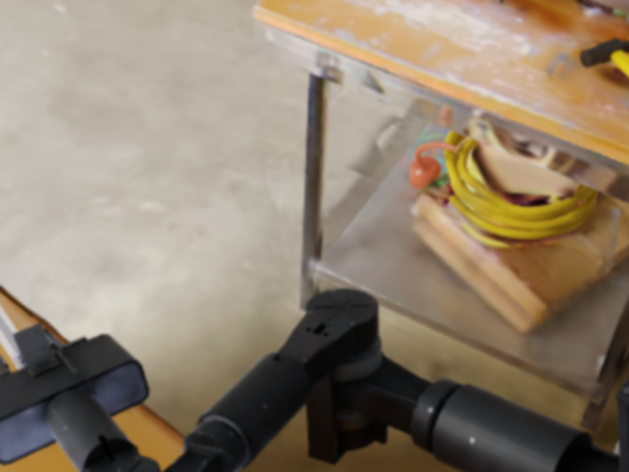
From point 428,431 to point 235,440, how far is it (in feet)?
0.693

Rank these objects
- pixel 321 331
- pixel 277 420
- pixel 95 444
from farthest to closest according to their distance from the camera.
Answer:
1. pixel 321 331
2. pixel 277 420
3. pixel 95 444

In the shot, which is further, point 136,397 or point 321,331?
point 321,331

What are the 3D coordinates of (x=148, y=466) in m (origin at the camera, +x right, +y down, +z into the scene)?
(-0.130, 0.180, 0.894)

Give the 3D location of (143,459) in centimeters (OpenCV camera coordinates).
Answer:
(-13.5, 17.7, 90.3)

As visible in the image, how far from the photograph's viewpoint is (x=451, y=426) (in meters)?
1.068

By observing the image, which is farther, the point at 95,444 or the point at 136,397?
the point at 136,397

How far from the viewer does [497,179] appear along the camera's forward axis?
2.231m

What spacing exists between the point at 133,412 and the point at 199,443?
5.76 inches

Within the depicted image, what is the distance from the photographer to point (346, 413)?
3.844ft

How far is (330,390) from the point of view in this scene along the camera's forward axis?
113.8 centimetres

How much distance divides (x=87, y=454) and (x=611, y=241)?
5.136 feet

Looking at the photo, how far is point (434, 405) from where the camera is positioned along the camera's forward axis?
3.572ft

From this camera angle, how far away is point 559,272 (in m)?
2.202

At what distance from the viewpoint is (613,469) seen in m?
1.016

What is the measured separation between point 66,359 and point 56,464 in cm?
10.5

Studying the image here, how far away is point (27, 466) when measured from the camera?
3.466 ft
